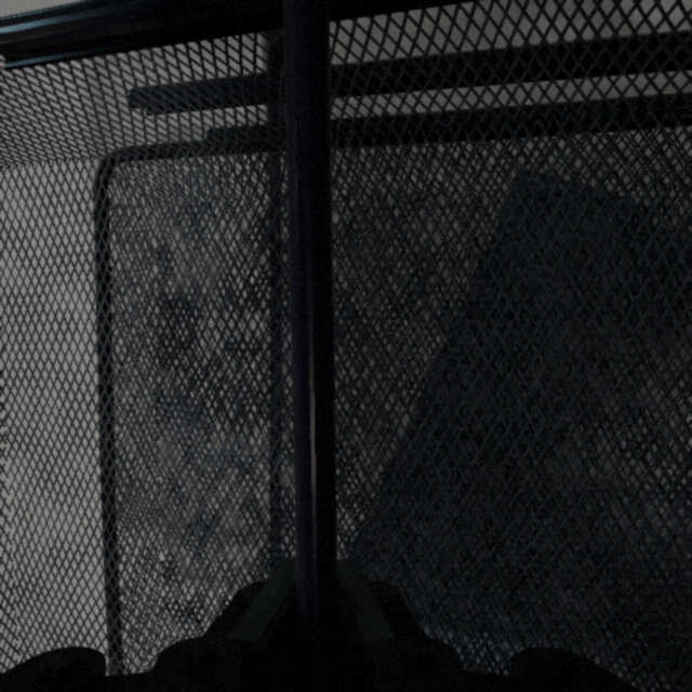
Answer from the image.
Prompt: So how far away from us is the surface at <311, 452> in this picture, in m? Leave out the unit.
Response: 0.112

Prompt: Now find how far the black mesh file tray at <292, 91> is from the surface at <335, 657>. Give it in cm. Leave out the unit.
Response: 9.3

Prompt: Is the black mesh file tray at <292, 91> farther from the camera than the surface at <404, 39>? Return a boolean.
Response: False

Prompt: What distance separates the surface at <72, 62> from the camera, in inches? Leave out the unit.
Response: 16.8

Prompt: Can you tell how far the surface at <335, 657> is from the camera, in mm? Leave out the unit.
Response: 118

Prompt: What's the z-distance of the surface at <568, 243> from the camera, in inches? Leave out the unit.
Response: 6.6

